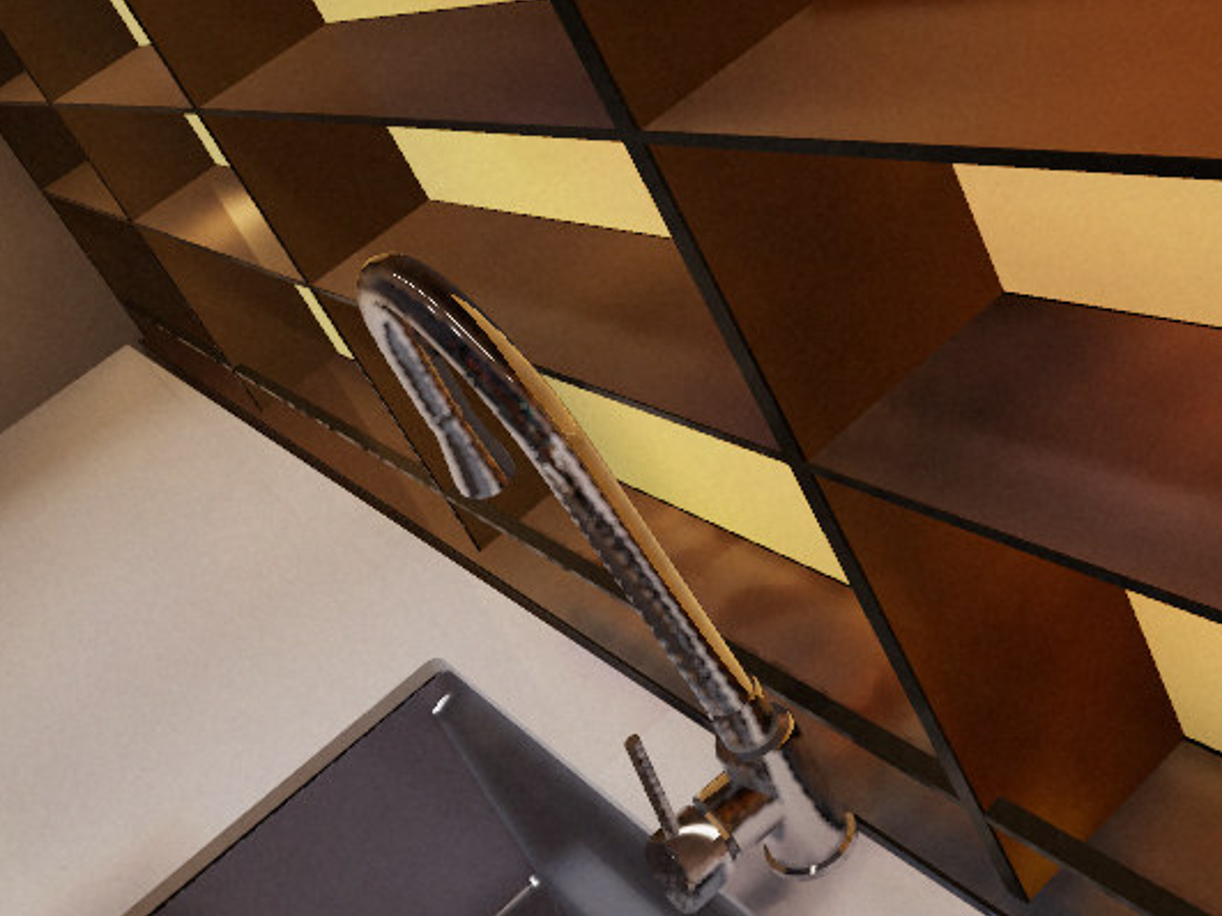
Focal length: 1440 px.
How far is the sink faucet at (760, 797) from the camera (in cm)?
73.9
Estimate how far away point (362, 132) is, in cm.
108.2
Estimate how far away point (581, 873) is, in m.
0.999
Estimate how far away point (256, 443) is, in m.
1.640
